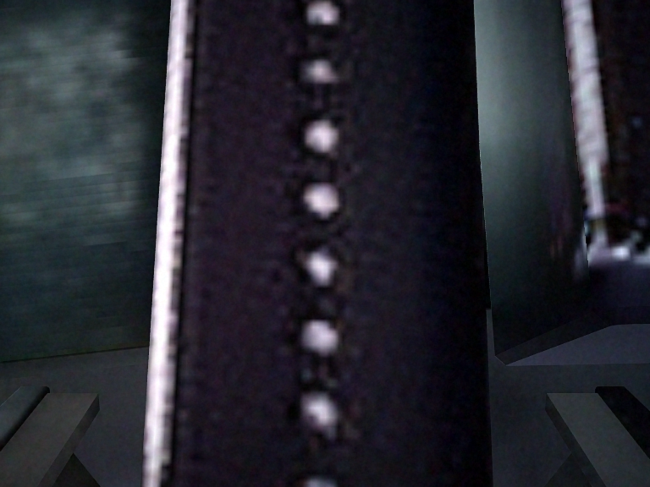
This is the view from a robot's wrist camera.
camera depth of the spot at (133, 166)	189 millimeters.
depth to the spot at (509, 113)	159 millimeters.
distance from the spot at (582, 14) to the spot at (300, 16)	44 millimeters.
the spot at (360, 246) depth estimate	110 millimeters.
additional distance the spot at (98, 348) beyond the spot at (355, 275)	70 millimeters.
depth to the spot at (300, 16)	119 millimeters.
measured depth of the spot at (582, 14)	121 millimeters.
